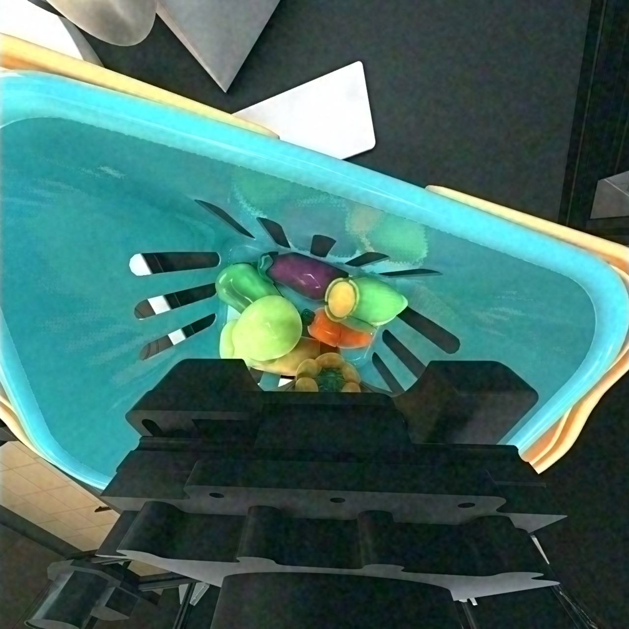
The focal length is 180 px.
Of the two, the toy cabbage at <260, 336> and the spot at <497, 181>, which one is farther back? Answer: the spot at <497, 181>
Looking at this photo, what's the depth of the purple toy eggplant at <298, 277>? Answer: 144 mm
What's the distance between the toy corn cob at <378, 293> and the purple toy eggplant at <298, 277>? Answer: 62 mm
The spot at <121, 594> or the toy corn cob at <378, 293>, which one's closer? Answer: the toy corn cob at <378, 293>
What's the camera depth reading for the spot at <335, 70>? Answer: 131 mm
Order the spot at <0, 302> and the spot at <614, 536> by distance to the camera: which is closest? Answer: the spot at <0, 302>
